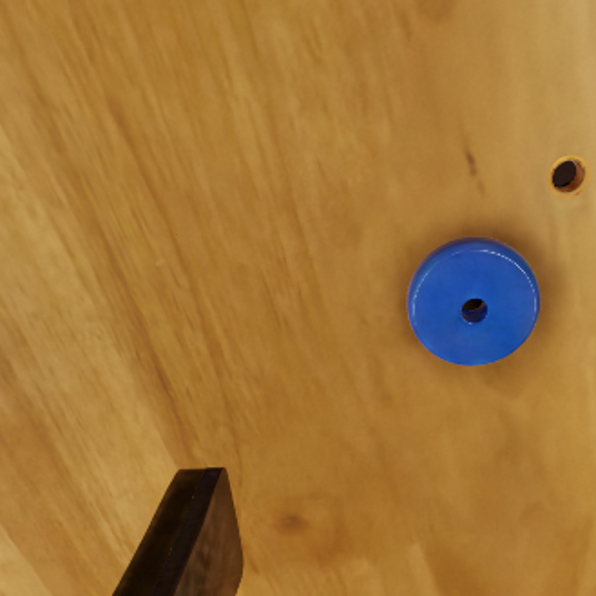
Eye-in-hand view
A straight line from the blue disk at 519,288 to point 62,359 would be 0.15 m long.
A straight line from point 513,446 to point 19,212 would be 0.17 m long.
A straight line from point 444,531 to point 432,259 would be 0.11 m long.
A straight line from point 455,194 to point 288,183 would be 0.05 m long.
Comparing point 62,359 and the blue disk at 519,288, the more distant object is point 62,359.
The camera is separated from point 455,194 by 0.17 m.
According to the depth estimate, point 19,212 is 0.20 m from the camera.
